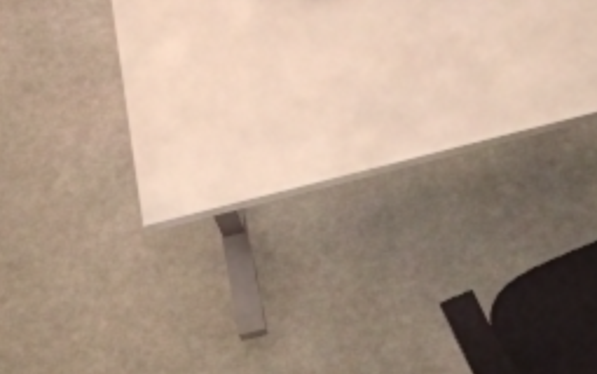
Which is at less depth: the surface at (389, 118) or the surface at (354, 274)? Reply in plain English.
Between the surface at (354, 274) and the surface at (389, 118), the nearer to the camera turns out to be the surface at (389, 118).
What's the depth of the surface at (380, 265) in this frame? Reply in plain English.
The surface at (380, 265) appears at a camera distance of 3.66 m.
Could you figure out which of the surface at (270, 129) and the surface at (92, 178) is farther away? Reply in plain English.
As for the surface at (270, 129) and the surface at (92, 178), the farther away is the surface at (92, 178).
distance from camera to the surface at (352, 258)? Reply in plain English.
From the lens, the surface at (352, 258) is about 3.68 m away.
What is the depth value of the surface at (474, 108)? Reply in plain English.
Looking through the camera, the surface at (474, 108) is about 2.99 m away.
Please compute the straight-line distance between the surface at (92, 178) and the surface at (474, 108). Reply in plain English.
The surface at (92, 178) and the surface at (474, 108) sit about 1.36 m from each other.
